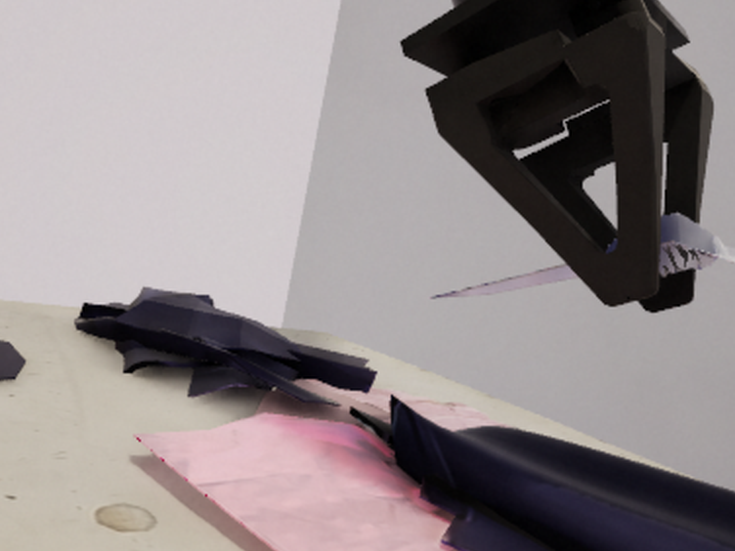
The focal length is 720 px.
what is distance of the spot at pixel (333,512) to the camera
Round it.
roughly 0.22 metres
The spot at pixel (139,526) — depth? Round it.
roughly 0.19 metres
Could you estimate how far the spot at pixel (83,358) is from the camera? Round it.
roughly 0.35 metres
